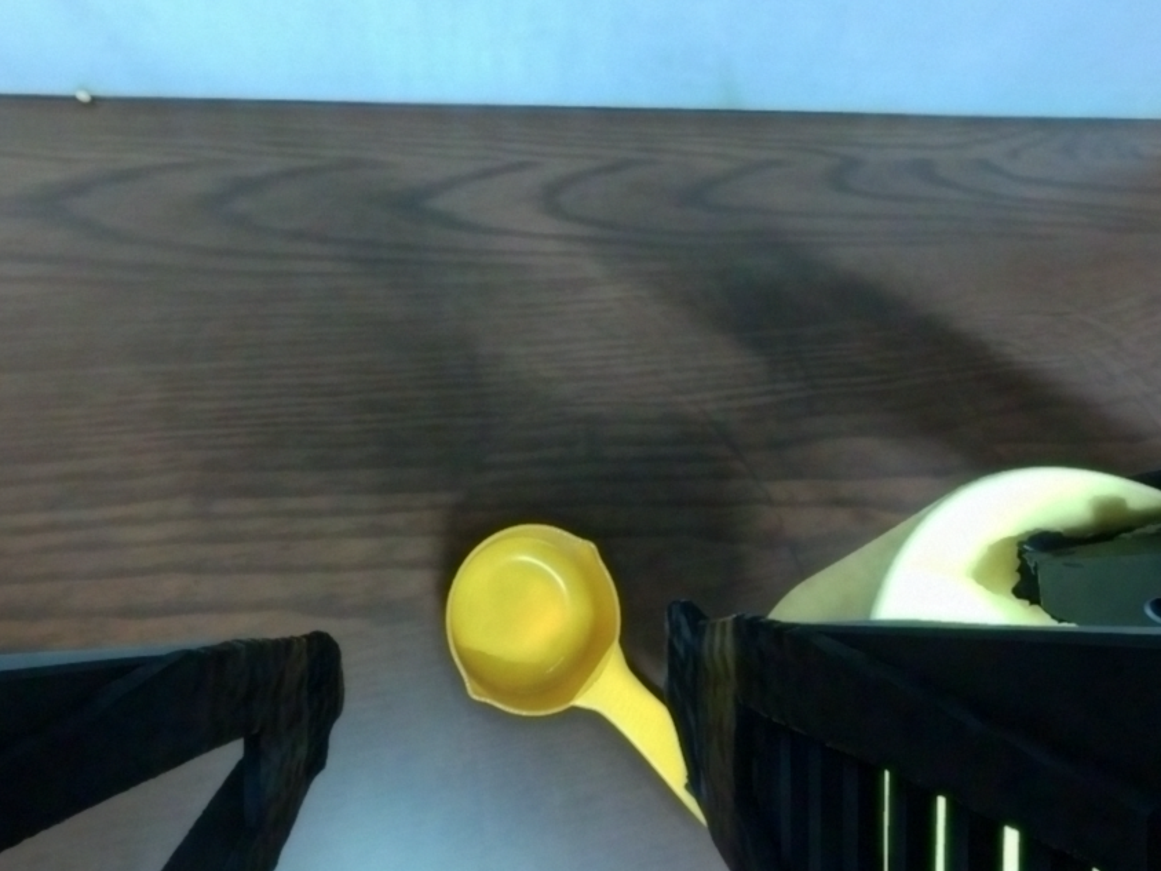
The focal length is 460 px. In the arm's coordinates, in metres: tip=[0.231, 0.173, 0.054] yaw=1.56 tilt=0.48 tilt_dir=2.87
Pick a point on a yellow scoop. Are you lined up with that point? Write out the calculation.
Yellow scoop: pixel (562, 611)
Going straight down, the gripper lands at: (471, 667)
Gap right in the image: about 0.039 m
Gap up in the image: about 0.022 m
Image right, in the arm's axes = (cos(yaw), sin(yaw)) = (cos(1.56), sin(1.56)) = (0.011, 1.000)
Image up, in the arm's axes = (-sin(yaw), cos(yaw)) = (-1.000, 0.011)
Move = gap right * image right + gap up * image up = 0.039 * (0.011, 1.000) + 0.022 * (-1.000, 0.011) = (-0.022, 0.039) m
New position = tip + move = (0.231, 0.173) + (-0.022, 0.039) = (0.209, 0.212) m
Distance to move = sqrt((-0.022)^2 + 0.039^2) = 0.045 m
Lined up (within 0.02 m)? 0.045 >= 0.02, so no
